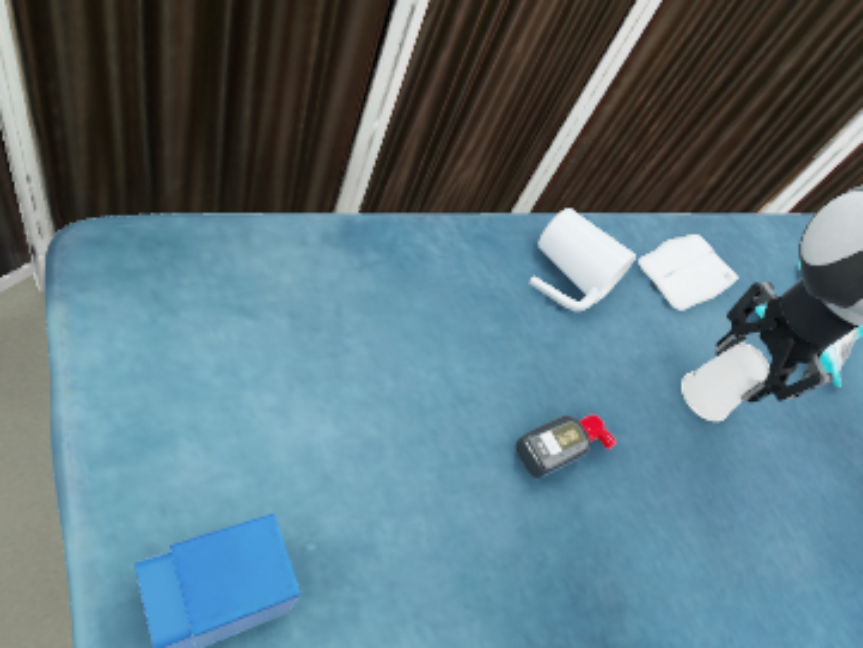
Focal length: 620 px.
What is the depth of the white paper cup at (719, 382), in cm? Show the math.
True span ≈ 10.6 cm
Endpoints: (692, 408), (755, 349)
Apparent span = √((755 - 692)² + (408 - 349)²) = 86 px
Depth = focal length · true span / apparent span = 620 · 10.6 / 86 = 76.4 cm
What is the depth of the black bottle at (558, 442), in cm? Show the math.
True span ≈ 8.1 cm
Endpoints: (521, 461), (585, 429)
Apparent span = √((585 - 521)² + (461 - 429)²) = 72 px
Depth = focal length · true span / apparent span = 620 · 8.1 / 72 = 69.8 cm
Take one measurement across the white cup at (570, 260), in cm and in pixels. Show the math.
True span ≈ 12.2 cm
Endpoints: (540, 239), (610, 289)
Apparent span = √((610 - 540)² + (289 - 239)²) = 86 px
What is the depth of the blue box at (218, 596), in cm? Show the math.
True span ≈ 7.7 cm
Endpoints: (200, 535), (231, 635)
Apparent span = √((231 - 200)² + (635 - 535)²) = 105 px
Depth = focal length · true span / apparent span = 620 · 7.7 / 105 = 45.5 cm
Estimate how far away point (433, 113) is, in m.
1.183
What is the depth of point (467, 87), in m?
1.173
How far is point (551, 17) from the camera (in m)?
1.140
